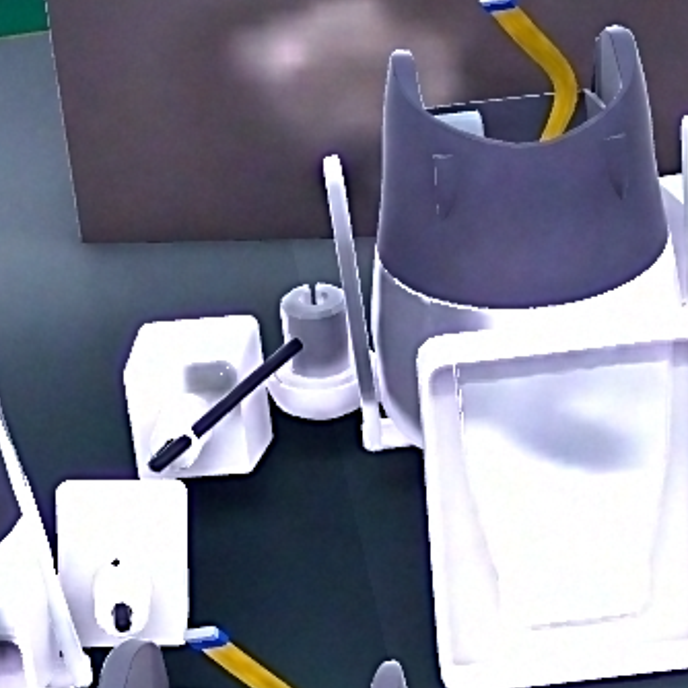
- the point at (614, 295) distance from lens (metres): 1.18
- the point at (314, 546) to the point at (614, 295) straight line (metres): 0.17
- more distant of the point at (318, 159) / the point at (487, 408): point at (318, 159)
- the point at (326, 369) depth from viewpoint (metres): 1.25
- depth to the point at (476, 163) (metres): 1.15
